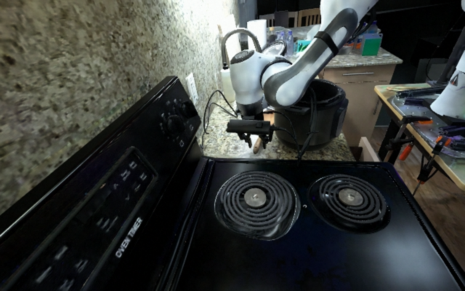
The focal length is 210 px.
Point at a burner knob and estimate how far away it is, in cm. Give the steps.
Position in the image: (175, 126)
Endpoints: (170, 115), (179, 133)
Span in the image = sqrt((179 - 170)^2 + (133 - 115)^2) = 20 px
Real span: about 4.4 cm
Distance from the camera = focal length * real span / span in the image = 210 * 4.4 / 20 = 46.2 cm
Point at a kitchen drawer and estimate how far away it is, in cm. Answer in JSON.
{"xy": [337, 77], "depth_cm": 154.9}
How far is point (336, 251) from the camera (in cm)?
42.2
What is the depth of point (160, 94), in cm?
46.6
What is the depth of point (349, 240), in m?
0.437
